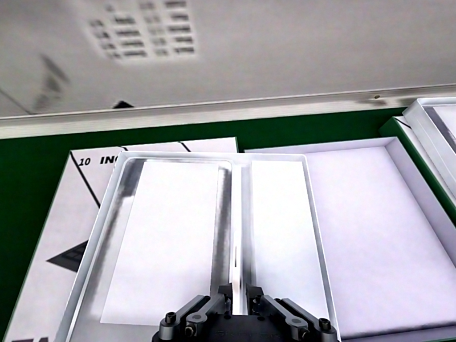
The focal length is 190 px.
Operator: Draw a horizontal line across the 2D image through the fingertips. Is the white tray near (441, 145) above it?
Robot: Yes.
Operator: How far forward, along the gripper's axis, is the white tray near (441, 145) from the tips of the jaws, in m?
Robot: 0.032 meters forward.
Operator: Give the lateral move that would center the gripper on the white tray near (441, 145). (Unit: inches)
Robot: Estimate: 11.8 inches to the right.
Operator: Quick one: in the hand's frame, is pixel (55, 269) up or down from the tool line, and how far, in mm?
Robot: Go 11 millimeters up.
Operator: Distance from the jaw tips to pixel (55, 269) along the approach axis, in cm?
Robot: Around 1.6 centimeters to go.
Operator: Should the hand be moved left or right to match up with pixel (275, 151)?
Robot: I'd say right.
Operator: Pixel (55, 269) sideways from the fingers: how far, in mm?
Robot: It's 218 millimeters to the left.
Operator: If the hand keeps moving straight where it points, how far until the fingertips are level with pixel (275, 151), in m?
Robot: I'd say 0.075 meters.
